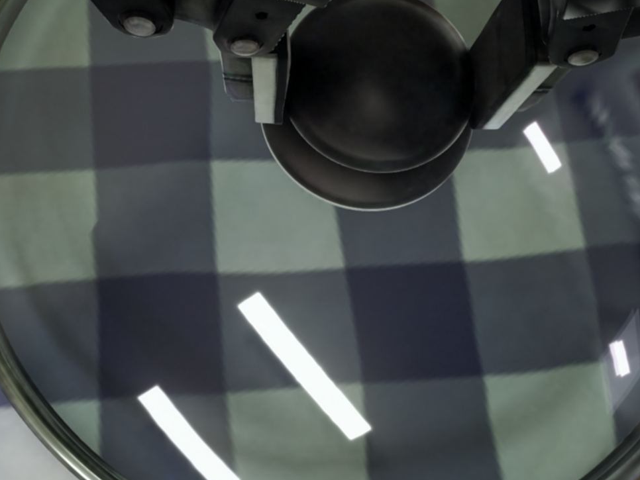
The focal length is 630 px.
camera depth of the surface at (584, 24): 11.1 cm.
farther one between the surface at (450, 126) and the surface at (282, 48): The surface at (450, 126).
camera distance difference the surface at (342, 167) vs the surface at (152, 31): 5.6 cm.
lens-to-surface at (286, 136) distance: 16.5 cm.
measured depth of the surface at (551, 40): 11.6 cm.
